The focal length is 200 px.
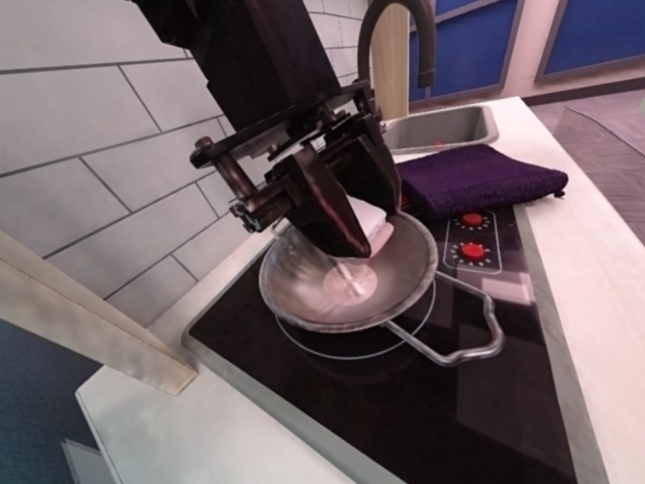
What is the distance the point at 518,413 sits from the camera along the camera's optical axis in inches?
2.81

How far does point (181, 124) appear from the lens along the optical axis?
0.156 metres

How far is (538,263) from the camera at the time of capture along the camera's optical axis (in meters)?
0.112

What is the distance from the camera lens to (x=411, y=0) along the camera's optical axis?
0.806ft

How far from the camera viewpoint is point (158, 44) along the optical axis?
138mm

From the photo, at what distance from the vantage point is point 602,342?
84 mm

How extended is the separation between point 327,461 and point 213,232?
17.7 centimetres

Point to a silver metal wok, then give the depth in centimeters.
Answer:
(381, 284), 12.6 centimeters

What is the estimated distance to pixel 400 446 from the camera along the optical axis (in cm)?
7.2

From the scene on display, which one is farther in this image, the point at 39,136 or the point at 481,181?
the point at 481,181

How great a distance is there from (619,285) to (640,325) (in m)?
0.022

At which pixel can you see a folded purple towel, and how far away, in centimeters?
[469, 179], 16.2 centimeters

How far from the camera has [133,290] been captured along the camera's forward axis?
14.3 cm

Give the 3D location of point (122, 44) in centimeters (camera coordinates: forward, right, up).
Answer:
(12.4, -12.2, 12.0)

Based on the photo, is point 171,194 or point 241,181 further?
point 171,194

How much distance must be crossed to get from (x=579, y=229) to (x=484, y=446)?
14.7cm

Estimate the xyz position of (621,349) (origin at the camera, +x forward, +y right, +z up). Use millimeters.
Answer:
(81, 120, -43)

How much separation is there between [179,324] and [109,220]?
3.23 inches

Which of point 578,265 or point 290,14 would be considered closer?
point 290,14
